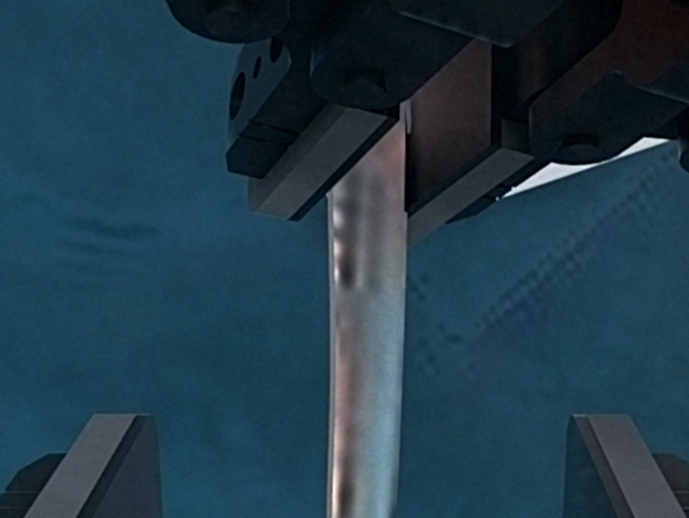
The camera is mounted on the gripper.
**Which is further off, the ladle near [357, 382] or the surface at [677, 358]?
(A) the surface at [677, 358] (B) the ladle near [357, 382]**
A

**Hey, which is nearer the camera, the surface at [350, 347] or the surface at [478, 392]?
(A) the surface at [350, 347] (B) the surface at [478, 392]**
A

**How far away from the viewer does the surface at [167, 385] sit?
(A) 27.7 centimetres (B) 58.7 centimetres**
A

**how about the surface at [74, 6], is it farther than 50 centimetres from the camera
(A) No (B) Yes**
A

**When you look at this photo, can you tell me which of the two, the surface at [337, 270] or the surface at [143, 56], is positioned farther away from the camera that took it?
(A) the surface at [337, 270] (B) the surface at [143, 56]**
B

